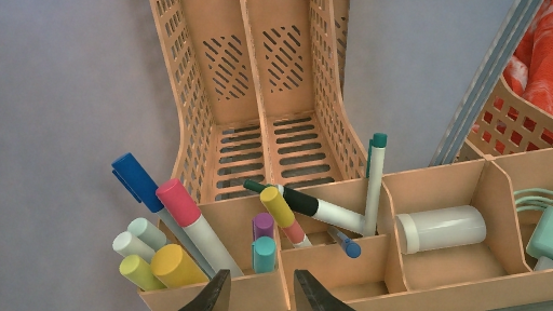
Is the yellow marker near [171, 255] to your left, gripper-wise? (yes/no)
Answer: yes
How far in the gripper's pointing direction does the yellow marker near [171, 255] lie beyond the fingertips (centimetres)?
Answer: Something like 2.2 centimetres.
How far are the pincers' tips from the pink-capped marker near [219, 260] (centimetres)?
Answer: Around 9.2 centimetres, I'd say.
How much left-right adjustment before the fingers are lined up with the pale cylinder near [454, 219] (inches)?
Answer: That's 5.5 inches to the right.
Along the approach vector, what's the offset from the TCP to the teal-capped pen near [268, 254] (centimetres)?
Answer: Around 1.4 centimetres forward.
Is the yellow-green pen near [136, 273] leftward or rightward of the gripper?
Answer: The answer is left.
